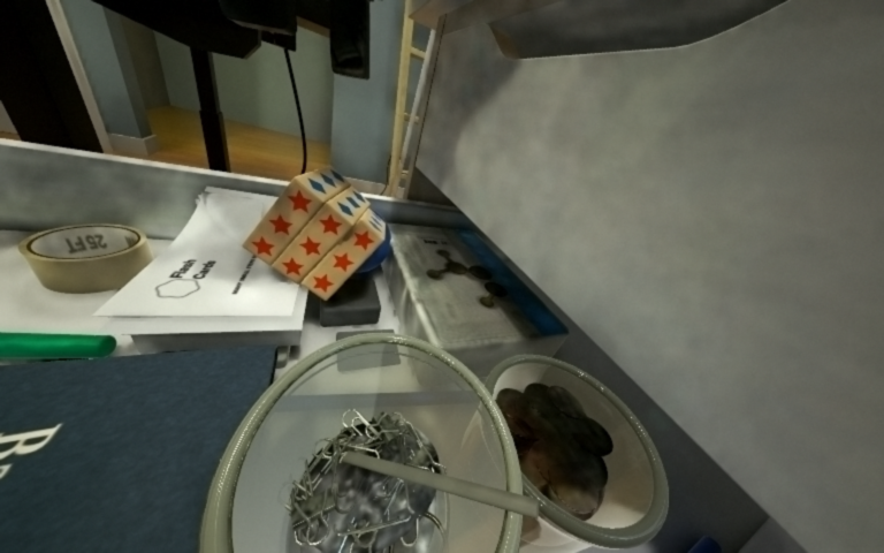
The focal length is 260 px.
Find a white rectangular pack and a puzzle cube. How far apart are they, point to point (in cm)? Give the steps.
White rectangular pack: at (202, 256), depth ≈ 16.2 cm
Puzzle cube: at (306, 239), depth ≈ 14.9 cm
Difference across the image ≈ 7.3 cm
Depth difference = 16.2 − 14.9 = 1.3 cm
Distance = √(difference across the image² + depth difference²) = √(7.3² + 1.3²) = 7.4 cm
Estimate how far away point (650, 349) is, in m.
0.074
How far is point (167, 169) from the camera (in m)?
0.190
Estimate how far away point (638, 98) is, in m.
0.079
